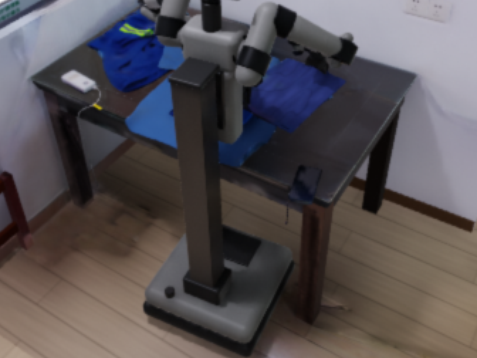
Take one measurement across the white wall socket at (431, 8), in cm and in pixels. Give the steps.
Actual size: about 17.1 cm
Opposite edges: (407, 2), (451, 13)
Size in the image = sqrt((451 - 407)^2 + (13 - 2)^2) = 45 px
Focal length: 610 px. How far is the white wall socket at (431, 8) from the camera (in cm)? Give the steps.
Depth = focal length * actual size / size in the image = 610 * 17.1 / 45 = 231.8 cm
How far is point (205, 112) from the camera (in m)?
1.84
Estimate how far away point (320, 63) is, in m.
2.25
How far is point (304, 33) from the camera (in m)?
1.81
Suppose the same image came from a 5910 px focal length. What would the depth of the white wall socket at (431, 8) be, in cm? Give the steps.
Depth = focal length * actual size / size in the image = 5910 * 17.1 / 45 = 2245.8 cm
